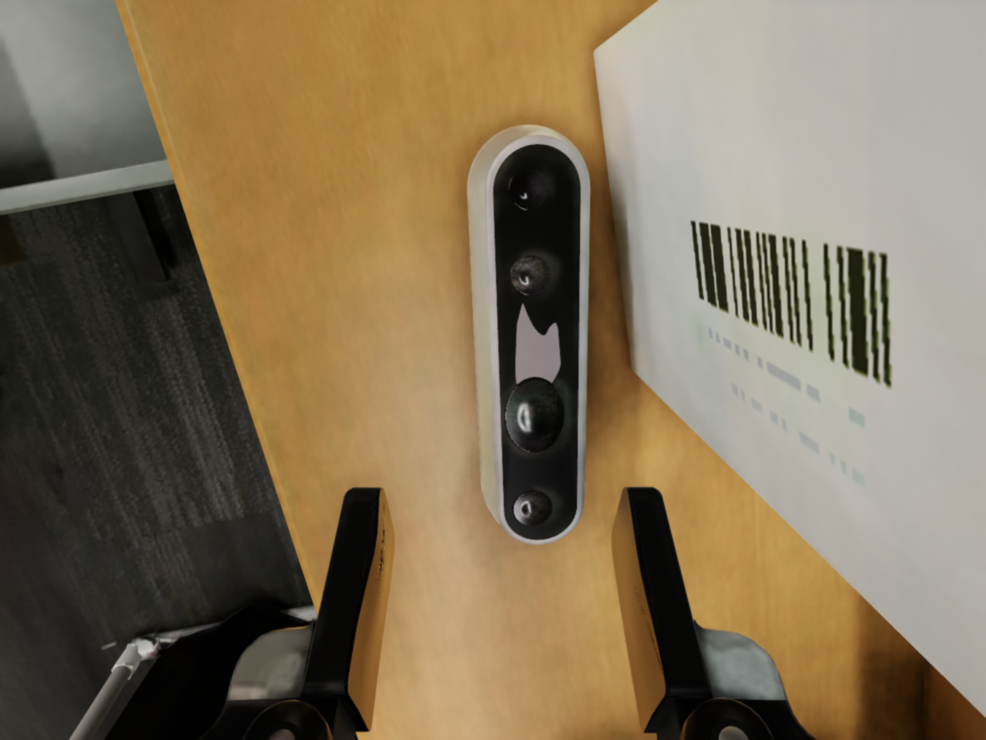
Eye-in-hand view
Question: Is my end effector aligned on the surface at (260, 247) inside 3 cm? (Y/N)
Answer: N.

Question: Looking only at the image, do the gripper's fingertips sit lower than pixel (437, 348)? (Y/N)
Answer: Y.

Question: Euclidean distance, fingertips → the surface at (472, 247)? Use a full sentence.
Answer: From the end effector fingertips to the surface at (472, 247) it is 5.2 cm.

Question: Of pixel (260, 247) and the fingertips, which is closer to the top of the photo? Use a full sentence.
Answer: Pixel (260, 247) is closer to the top edge than the fingertips.

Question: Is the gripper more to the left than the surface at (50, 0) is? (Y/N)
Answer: N.

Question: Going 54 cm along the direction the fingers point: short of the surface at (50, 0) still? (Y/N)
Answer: N.

